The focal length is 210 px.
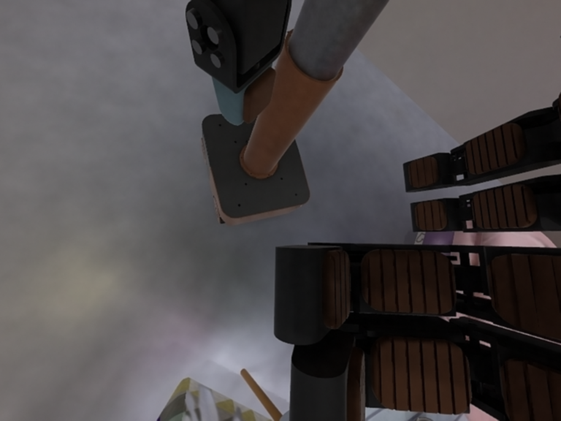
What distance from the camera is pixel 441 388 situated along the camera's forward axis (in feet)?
0.179

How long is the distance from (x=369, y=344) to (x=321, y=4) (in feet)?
1.628

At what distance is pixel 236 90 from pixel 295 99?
51.8cm

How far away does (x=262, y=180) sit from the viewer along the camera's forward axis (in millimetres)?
1007

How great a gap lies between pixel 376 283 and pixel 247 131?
1.078 m

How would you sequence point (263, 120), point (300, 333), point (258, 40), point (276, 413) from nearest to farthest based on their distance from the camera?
point (300, 333) < point (258, 40) < point (263, 120) < point (276, 413)

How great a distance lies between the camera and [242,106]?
0.276 feet

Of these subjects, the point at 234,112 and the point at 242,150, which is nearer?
the point at 234,112

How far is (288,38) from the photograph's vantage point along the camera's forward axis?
1.568 feet

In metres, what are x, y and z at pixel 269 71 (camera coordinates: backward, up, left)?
(-0.081, 0.055, 0.004)

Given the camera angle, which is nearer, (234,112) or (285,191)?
(234,112)

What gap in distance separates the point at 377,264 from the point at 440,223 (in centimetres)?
8.6

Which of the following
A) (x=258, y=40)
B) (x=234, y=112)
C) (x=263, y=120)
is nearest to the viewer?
(x=258, y=40)

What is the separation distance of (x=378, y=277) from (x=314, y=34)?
1.616ft

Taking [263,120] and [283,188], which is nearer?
[263,120]

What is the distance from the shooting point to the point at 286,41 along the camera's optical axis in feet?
1.537

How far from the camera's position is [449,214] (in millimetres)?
118

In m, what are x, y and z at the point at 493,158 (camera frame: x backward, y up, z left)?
(-0.092, 0.023, -0.096)

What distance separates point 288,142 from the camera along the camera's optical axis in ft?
2.417

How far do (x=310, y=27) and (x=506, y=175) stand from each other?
0.448 m

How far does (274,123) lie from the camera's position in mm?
638

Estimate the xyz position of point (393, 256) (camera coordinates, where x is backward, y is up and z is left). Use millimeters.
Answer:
(-62, -14, -34)

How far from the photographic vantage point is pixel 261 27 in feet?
0.201
